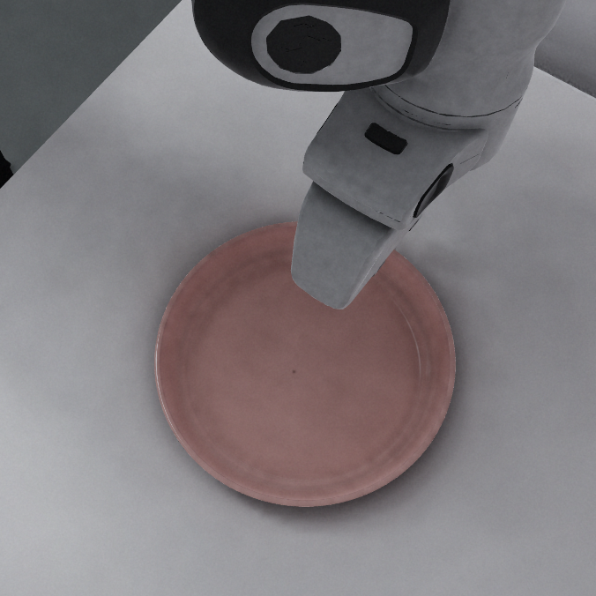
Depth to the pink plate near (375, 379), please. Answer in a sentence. Its depth is about 603 millimeters.
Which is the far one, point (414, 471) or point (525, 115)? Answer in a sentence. Point (525, 115) sits farther back.
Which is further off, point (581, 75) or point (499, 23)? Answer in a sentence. That's point (581, 75).
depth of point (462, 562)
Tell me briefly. Around 561 millimeters.
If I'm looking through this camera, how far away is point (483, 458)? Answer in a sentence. I'd say 587 millimeters.
